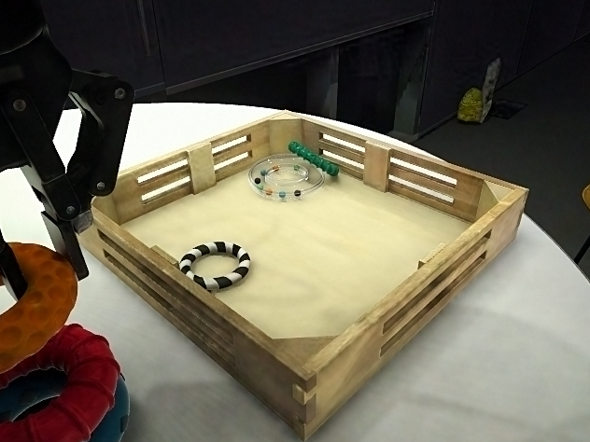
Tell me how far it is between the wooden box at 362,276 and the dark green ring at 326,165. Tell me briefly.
Approximately 159 millimeters.
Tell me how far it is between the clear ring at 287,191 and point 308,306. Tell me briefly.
Approximately 158 millimeters.
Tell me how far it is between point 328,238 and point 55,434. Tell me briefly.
Approximately 278 millimeters.
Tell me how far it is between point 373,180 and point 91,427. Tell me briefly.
Approximately 369 millimeters.
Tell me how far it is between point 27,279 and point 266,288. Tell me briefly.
Approximately 191 millimeters.
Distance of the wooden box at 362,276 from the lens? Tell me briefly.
Roughly 407 millimeters from the viewpoint.
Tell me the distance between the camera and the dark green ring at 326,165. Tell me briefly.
523 millimeters from the camera.
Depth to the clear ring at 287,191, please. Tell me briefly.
501 millimeters.
